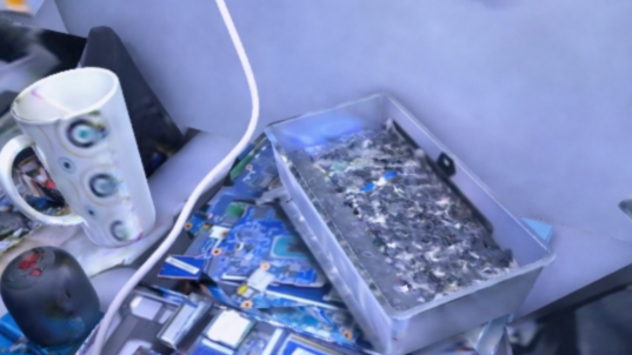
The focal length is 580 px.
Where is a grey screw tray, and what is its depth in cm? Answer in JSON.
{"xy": [293, 132], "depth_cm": 49.4}
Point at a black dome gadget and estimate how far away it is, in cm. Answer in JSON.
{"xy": [54, 295], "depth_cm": 43.7}
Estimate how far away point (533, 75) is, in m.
0.43
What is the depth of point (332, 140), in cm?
51.3
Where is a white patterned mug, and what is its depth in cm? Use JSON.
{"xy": [61, 121], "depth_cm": 44.9}
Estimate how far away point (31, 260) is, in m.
0.45
